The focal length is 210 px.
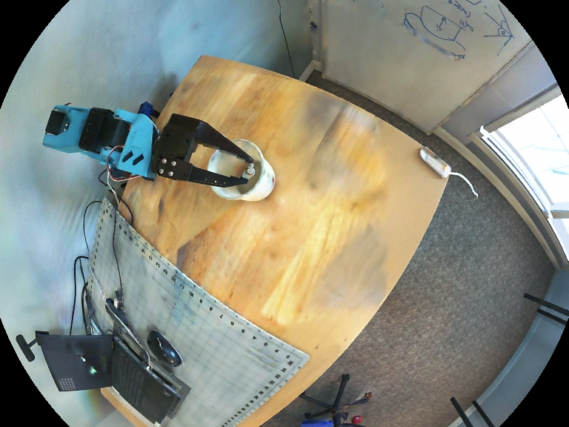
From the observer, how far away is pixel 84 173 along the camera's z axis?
0.346m

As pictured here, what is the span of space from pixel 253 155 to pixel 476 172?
1601mm

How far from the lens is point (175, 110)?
385mm

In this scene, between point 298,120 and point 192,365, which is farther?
point 192,365

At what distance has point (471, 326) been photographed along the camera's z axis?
992 millimetres

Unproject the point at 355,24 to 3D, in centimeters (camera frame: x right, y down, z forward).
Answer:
(32.8, -86.6, 64.0)

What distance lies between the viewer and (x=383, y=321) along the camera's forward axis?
112.6 cm

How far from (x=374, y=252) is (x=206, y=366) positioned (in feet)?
1.439

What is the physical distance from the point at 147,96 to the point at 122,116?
377 millimetres

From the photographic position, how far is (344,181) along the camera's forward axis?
32.9 cm

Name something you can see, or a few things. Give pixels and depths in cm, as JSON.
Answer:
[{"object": "laptop", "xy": [128, 375], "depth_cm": 39.8}, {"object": "white adapter", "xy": [435, 164], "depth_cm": 29.5}, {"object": "computer mouse", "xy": [153, 337], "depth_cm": 36.1}, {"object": "cutting mat", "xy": [227, 348], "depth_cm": 35.7}, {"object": "usb hub", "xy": [115, 307], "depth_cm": 40.0}]

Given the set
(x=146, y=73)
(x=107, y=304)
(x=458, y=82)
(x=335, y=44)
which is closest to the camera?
(x=146, y=73)

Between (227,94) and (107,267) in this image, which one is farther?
(107,267)

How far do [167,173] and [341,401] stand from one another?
191.1 centimetres

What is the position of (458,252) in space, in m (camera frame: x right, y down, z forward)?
(1.169, 0.262, 1.046)

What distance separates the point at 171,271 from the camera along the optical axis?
377 millimetres

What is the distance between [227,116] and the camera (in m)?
0.363

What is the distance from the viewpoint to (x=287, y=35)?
739 mm
